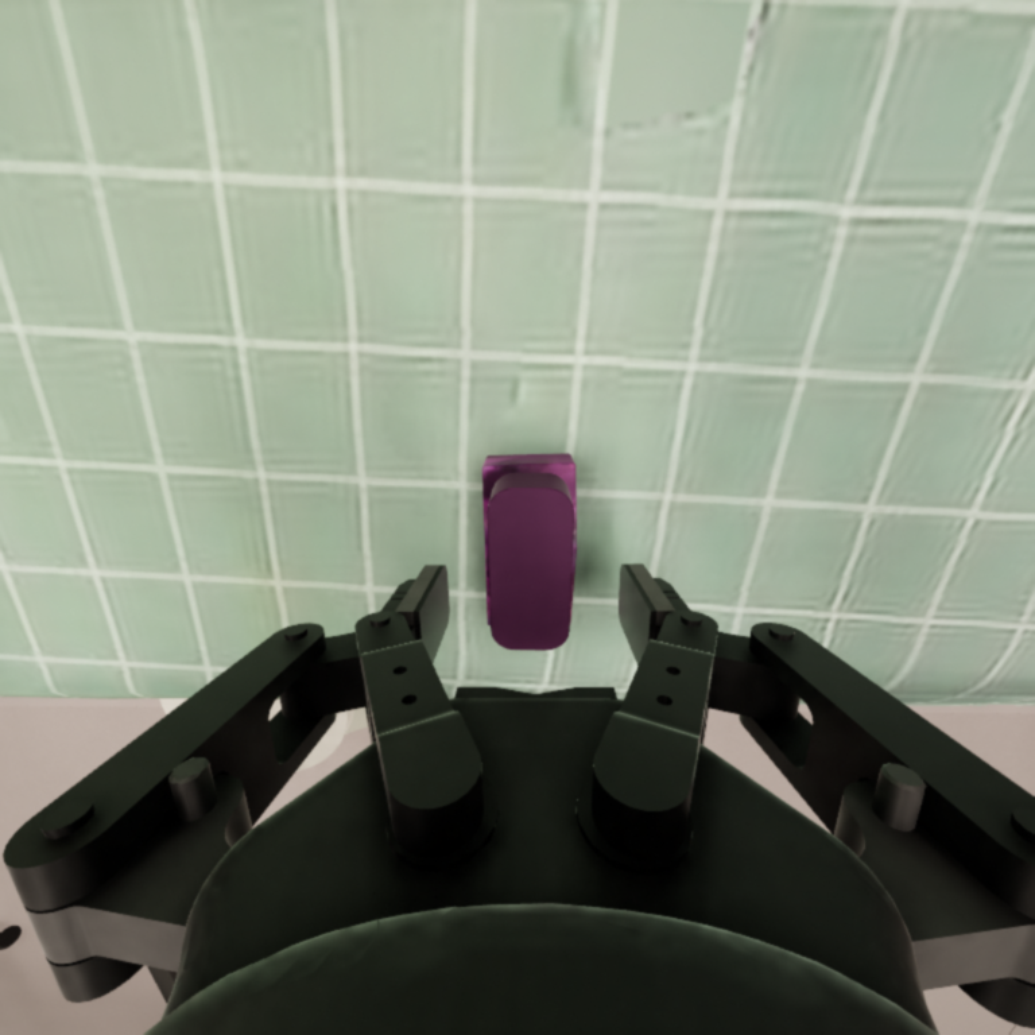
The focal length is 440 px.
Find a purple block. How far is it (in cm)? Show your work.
Position in the image: (537, 592)
Endpoints: (529, 454), (529, 650)
Apparent size = 650 - 454 = 196 px
Physical size ≈ 6.7 cm
Depth = focal length × physical size / apparent size = 440 × 6.7 / 196 = 15.0 cm
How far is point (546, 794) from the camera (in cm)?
6.2
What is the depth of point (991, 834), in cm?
5.5
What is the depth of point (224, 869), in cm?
5.4
